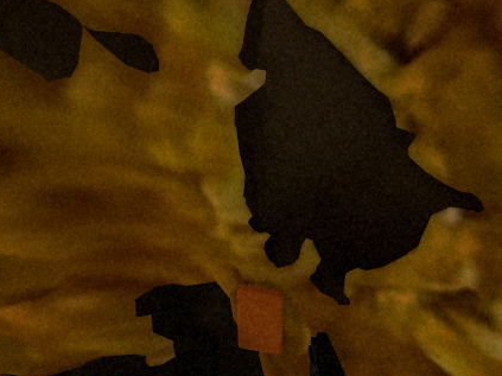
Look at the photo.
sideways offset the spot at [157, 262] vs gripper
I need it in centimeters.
Left 4.2 cm
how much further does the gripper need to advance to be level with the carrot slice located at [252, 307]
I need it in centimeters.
Around 1.8 cm
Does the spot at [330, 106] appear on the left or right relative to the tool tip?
Right
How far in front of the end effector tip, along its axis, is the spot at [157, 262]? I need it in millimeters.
Around 13 mm
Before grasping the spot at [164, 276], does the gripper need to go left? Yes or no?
Yes
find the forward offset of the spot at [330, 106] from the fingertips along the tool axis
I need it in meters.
Around 0.014 m
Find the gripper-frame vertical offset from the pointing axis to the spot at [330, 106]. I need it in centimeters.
Up 8.9 cm
